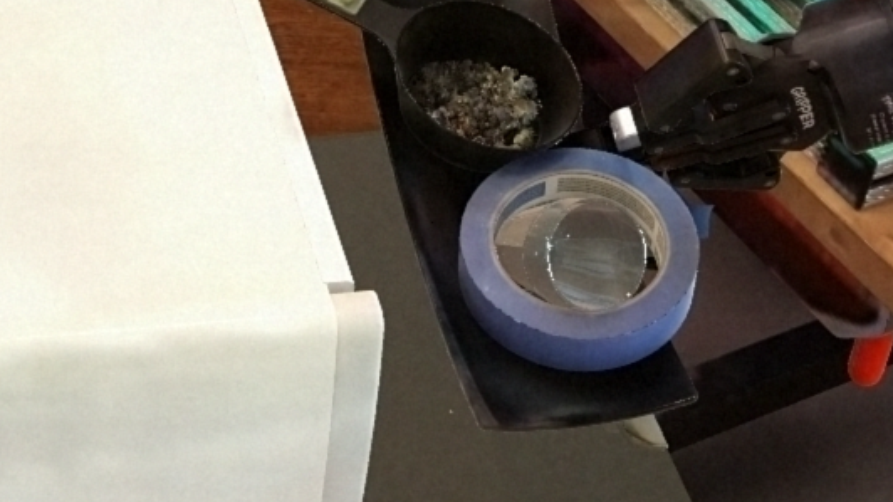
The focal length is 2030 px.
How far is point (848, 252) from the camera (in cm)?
118.9
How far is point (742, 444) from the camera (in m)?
2.005
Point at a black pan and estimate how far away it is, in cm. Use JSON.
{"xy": [470, 36], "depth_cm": 100.2}
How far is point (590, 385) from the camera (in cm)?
90.0
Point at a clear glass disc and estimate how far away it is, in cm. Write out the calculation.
Location: (573, 267)
Opposite edges: (570, 198), (570, 308)
Span in pixels = 308 - 198 = 110 px
Actual span ≈ 4.8 cm
Depth = focal length * actual span / span in pixels = 2030 * 4.8 / 110 = 88.6 cm
